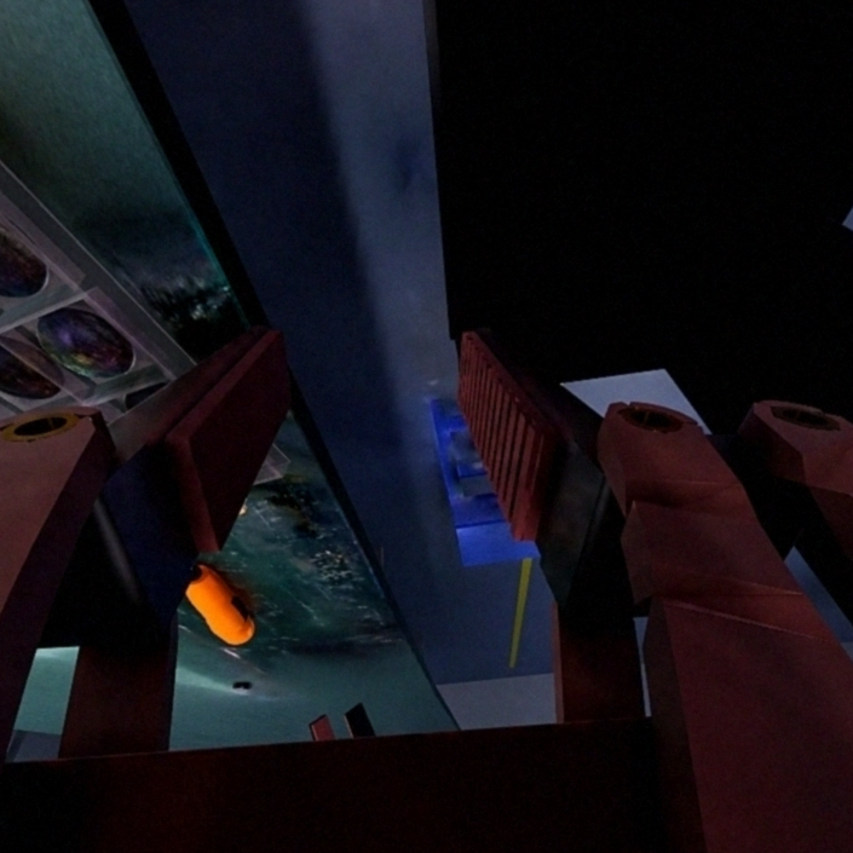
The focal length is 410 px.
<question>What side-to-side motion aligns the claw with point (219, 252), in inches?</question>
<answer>3.2 inches to the left</answer>
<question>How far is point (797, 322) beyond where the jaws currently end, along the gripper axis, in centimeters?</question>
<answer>18.1 centimeters</answer>
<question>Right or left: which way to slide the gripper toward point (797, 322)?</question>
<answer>right</answer>
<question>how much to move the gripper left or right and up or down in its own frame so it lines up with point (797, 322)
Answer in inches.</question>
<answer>12.2 inches to the right / 1.4 inches down</answer>
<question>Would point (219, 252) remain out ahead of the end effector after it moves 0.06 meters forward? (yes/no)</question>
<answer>yes</answer>
